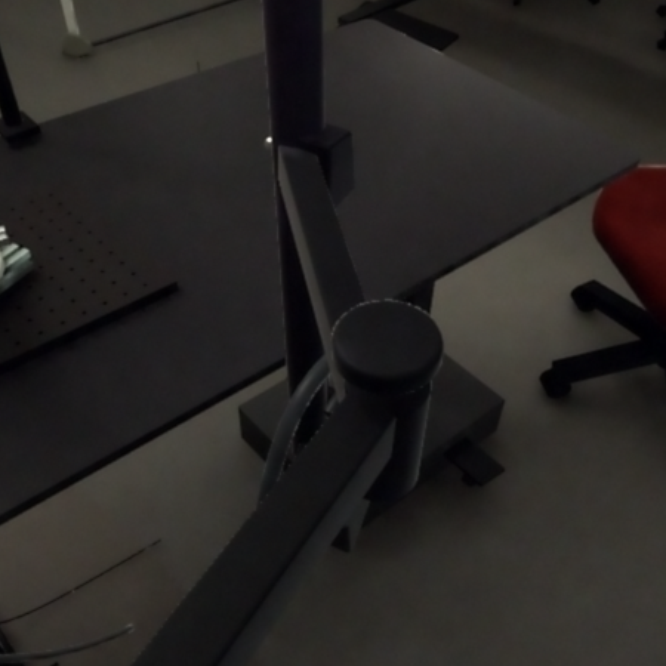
distance from camera to the point at (352, 610)?
1.44 m
Report the depth value at the point at (520, 524).
1.60 m
Relative to the camera, is the point at (24, 148) nearer than the point at (542, 532)?
yes
Work out how far the point at (116, 665) is from the camera's viewpoint.
1.35 m
